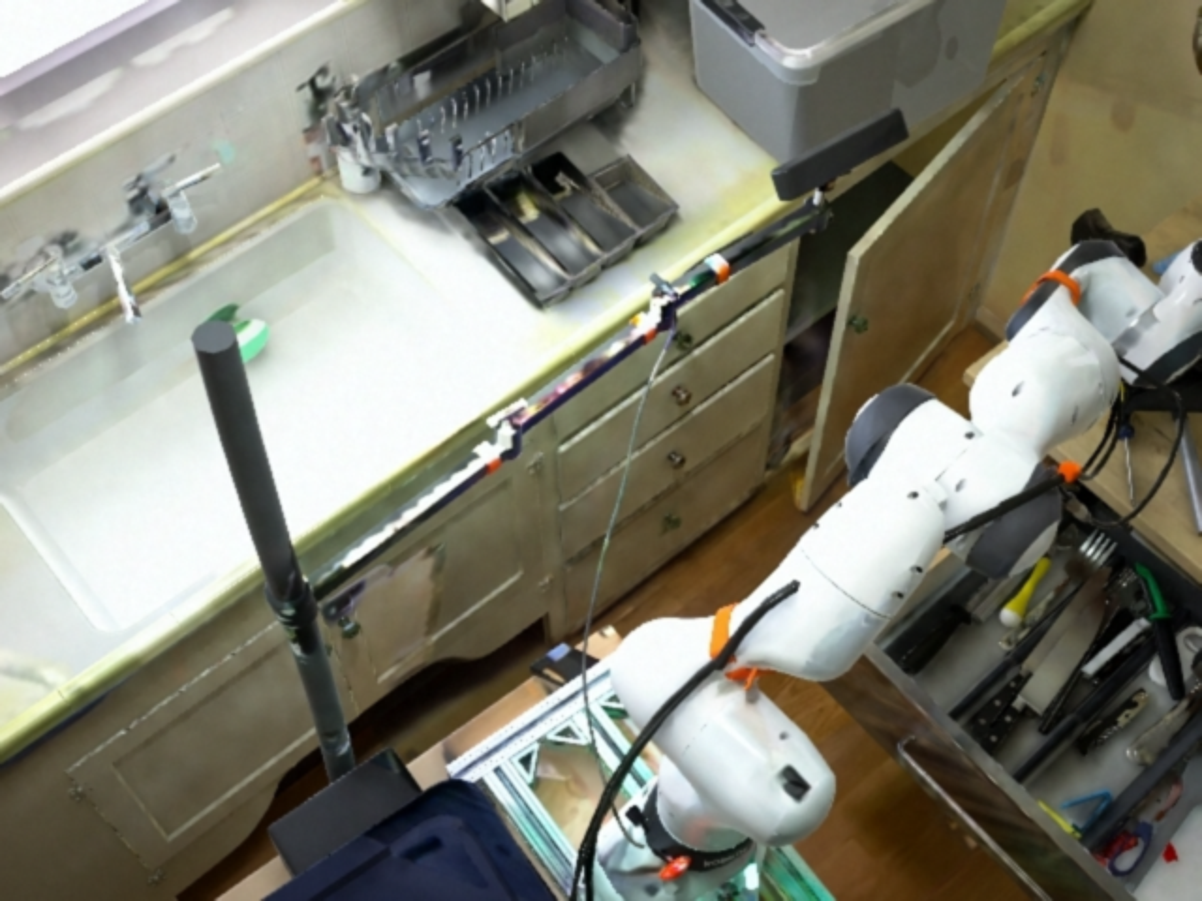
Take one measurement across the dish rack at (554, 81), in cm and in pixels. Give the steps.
Actual span ~ 43.7 cm
Opposite edges: (371, 166), (638, 19)
Span in pixels = sqrt((638 - 371)**2 + (166 - 19)**2) = 305 px
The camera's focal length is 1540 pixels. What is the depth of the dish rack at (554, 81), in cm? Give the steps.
Depth = focal length * actual span / span in pixels = 1540 * 43.7 / 305 = 220.6 cm
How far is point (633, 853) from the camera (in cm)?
166.0
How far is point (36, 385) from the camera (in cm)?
208.8
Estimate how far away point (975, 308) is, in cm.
313.9
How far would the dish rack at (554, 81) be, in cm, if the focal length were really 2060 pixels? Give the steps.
Depth = focal length * actual span / span in pixels = 2060 * 43.7 / 305 = 295.2 cm
